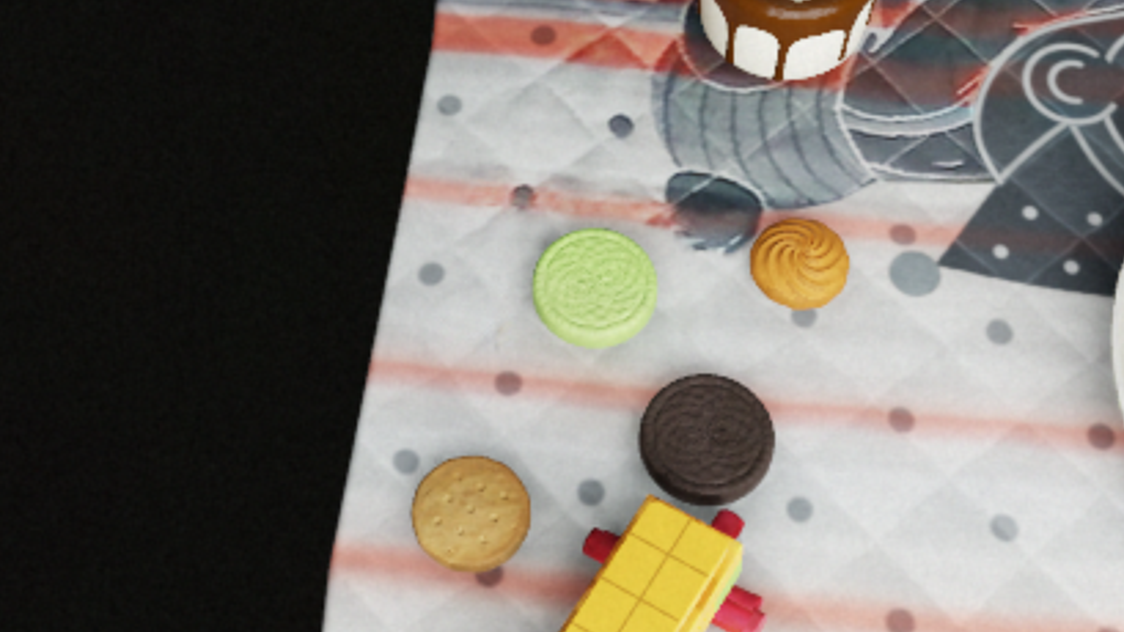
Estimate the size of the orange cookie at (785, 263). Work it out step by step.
Physical size ≈ 3.2 cm
Edge pixels: (750, 263), (849, 263)
Size in the image = 849 - 750 = 99 px
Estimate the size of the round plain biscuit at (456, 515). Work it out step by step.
Physical size ≈ 3.7 cm
Edge pixels: (410, 515), (530, 515)
Size in the image = 530 - 410 = 120 px
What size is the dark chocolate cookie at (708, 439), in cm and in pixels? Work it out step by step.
Physical size ≈ 4.3 cm
Edge pixels: (637, 439), (774, 439)
Size in the image = 774 - 637 = 137 px
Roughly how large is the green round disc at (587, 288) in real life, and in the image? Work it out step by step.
Physical size ≈ 4.1 cm
Edge pixels: (533, 288), (656, 288)
Size in the image = 656 - 533 = 123 px
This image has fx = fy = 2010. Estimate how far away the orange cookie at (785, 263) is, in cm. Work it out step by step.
Depth = focal length · physical size / size in the image = 2010 · 3.2 / 99 = 65.0 cm
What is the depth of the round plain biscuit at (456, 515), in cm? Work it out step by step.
Depth = focal length · physical size / size in the image = 2010 · 3.7 / 120 = 62.0 cm
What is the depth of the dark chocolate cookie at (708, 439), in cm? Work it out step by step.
Depth = focal length · physical size / size in the image = 2010 · 4.3 / 137 = 63.1 cm
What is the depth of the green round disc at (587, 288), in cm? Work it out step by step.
Depth = focal length · physical size / size in the image = 2010 · 4.1 / 123 = 67.0 cm
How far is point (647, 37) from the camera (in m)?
0.724
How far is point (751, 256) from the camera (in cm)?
67.2
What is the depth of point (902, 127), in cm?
70.2
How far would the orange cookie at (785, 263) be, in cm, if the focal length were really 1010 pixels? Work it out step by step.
Depth = focal length · physical size / size in the image = 1010 · 3.2 / 99 = 32.6 cm
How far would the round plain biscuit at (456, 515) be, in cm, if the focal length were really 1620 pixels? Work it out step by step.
Depth = focal length · physical size / size in the image = 1620 · 3.7 / 120 = 50.0 cm
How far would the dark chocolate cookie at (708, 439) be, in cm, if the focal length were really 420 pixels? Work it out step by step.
Depth = focal length · physical size / size in the image = 420 · 4.3 / 137 = 13.2 cm
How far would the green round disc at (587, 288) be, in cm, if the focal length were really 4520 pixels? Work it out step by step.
Depth = focal length · physical size / size in the image = 4520 · 4.1 / 123 = 150.7 cm
